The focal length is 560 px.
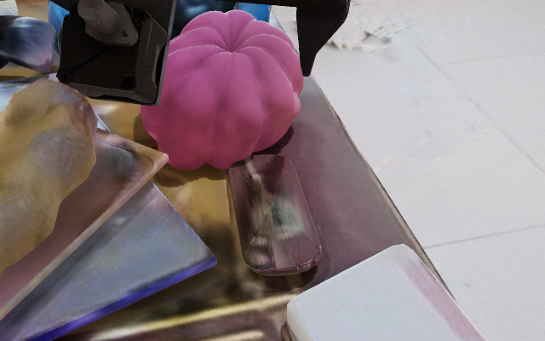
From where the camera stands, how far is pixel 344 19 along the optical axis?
0.23m

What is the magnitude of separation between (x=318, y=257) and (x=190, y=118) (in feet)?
0.33

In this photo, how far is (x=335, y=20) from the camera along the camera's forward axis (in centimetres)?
22.3

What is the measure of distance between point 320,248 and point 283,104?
0.306 ft

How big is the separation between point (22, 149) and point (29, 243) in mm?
41

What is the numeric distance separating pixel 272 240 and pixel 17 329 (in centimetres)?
11.1

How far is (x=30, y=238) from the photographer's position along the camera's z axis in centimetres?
22.8

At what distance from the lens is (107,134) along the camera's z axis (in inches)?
12.03

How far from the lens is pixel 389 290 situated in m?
0.23

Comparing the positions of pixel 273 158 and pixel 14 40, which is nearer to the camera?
pixel 273 158

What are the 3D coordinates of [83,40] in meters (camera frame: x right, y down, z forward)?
(-0.056, -0.039, 0.167)

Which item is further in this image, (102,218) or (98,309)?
(102,218)

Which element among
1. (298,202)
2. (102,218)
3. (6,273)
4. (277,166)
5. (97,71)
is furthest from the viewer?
(277,166)

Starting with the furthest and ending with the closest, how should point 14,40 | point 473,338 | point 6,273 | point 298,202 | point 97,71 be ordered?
point 14,40 > point 298,202 > point 6,273 > point 473,338 > point 97,71

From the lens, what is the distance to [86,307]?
0.746ft

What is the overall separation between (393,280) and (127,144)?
155 millimetres

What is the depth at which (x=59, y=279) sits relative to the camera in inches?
9.39

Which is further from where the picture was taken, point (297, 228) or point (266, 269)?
point (297, 228)

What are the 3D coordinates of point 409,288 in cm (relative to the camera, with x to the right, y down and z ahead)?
(5.6, 4.8, 23.0)

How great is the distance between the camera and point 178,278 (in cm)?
24.2

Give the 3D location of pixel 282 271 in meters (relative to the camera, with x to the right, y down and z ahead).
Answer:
(0.004, 0.044, 0.246)

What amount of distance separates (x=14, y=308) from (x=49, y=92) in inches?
4.04

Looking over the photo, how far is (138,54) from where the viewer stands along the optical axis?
164mm
